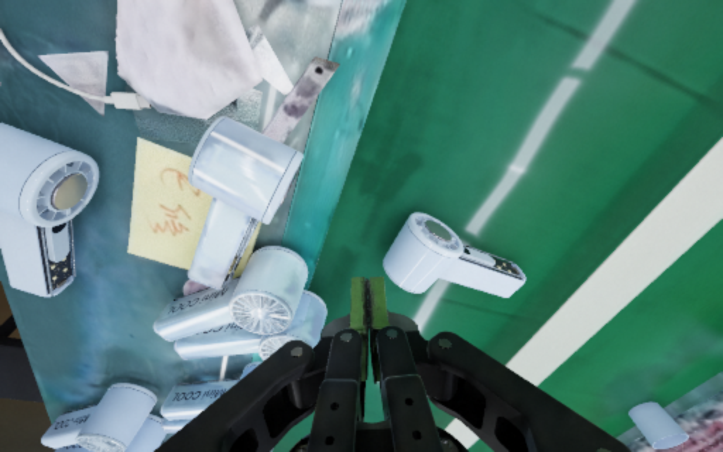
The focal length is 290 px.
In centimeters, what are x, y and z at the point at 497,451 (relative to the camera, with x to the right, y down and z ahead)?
(4.4, 7.3, 9.3)

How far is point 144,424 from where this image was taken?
0.401 metres

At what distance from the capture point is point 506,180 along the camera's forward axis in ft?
0.927

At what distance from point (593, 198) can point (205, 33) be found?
371mm

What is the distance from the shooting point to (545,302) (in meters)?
0.377

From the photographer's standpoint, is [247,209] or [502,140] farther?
[502,140]

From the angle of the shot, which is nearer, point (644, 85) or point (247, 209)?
point (247, 209)

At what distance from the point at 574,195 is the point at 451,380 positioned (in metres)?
0.281

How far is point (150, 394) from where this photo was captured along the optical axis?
0.379m

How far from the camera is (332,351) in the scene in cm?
10.6

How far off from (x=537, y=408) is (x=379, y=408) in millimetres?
486

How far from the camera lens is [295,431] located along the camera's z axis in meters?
0.516

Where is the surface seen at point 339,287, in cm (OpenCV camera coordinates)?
(-2.6, 7.3, 34.4)

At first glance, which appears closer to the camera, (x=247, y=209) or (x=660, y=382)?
(x=247, y=209)

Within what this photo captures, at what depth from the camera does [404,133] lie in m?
0.254

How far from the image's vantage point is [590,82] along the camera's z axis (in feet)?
0.789

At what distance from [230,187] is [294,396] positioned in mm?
133
